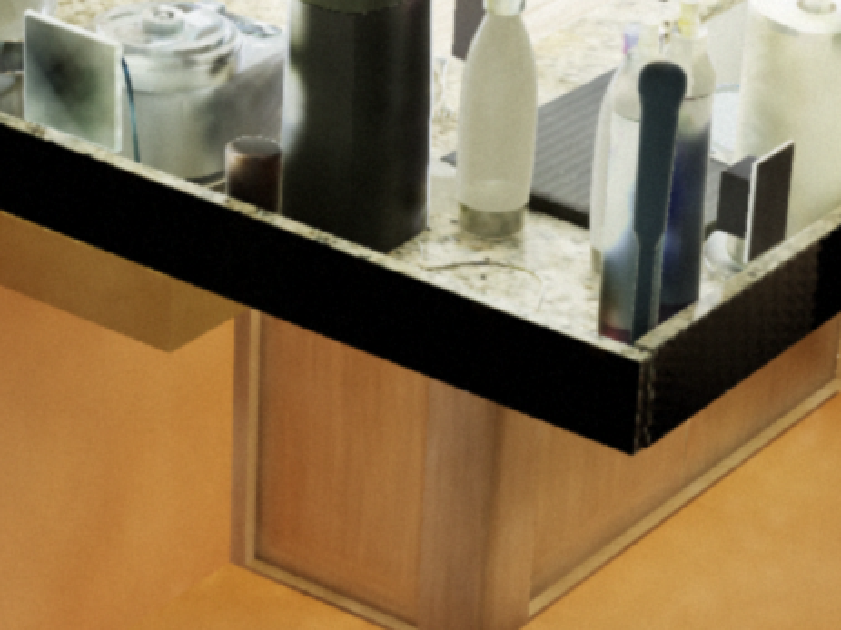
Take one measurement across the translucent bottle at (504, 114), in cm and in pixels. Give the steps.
Real span: about 8.4 cm
Opposite edges: (457, 112), (537, 116)
Span in pixels = sqrt((537 - 457)^2 + (116 - 112)^2) = 80 px
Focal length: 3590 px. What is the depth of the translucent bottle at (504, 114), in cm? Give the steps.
Distance = focal length * real span / span in pixels = 3590 * 8.4 / 80 = 376.9 cm
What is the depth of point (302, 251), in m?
3.605
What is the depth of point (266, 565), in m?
4.720
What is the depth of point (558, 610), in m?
4.687
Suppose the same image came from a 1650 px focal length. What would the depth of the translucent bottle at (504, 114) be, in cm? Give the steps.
Distance = focal length * real span / span in pixels = 1650 * 8.4 / 80 = 173.2 cm
